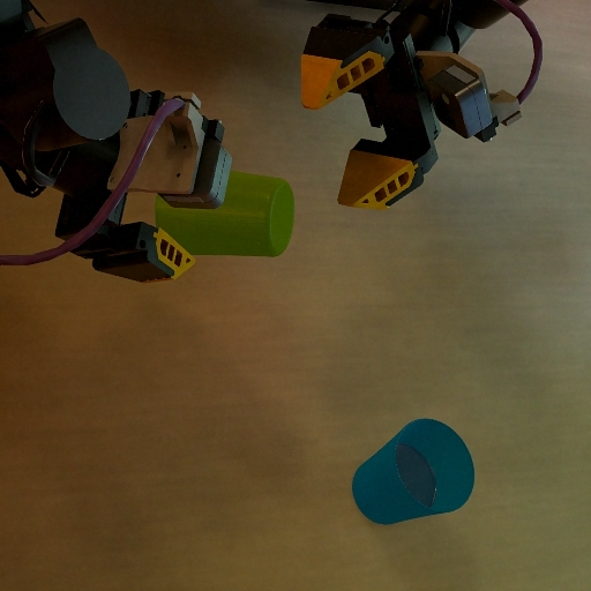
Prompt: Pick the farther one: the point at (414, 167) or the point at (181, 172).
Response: The point at (414, 167)

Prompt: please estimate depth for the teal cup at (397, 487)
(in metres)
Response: ~1.046 m

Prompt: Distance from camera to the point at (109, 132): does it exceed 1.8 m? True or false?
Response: False

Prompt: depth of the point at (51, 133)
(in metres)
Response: ~0.799 m

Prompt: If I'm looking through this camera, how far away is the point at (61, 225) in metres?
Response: ~0.931 m

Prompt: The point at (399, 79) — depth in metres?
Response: ~1.028 m

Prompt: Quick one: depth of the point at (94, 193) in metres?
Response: ~0.901 m

